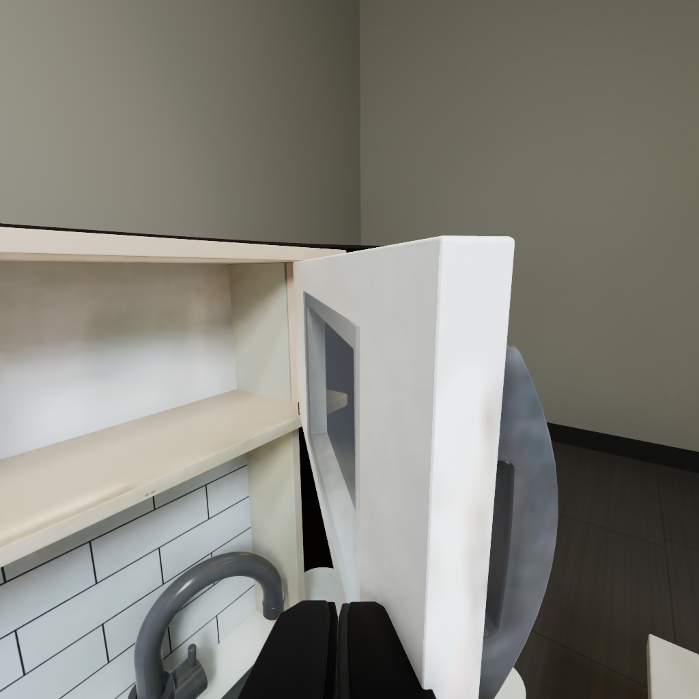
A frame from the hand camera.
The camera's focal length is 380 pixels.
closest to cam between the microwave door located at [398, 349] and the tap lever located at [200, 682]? microwave door
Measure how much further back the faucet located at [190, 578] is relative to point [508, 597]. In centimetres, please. 22.6
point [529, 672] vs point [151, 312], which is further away point [529, 672]
